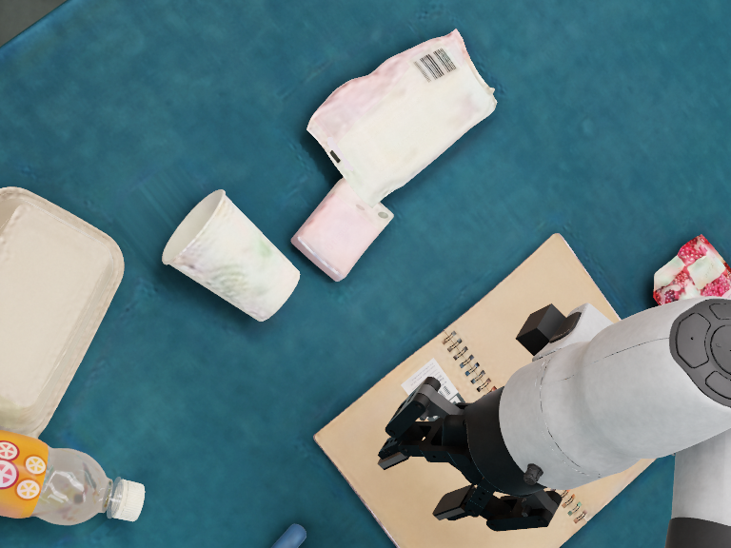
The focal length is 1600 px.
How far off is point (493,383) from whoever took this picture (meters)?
around 1.38 m
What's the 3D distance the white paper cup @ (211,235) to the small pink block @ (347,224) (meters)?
around 0.14 m
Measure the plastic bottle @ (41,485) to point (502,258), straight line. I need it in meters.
around 0.46 m
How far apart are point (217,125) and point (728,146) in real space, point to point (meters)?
around 0.50 m
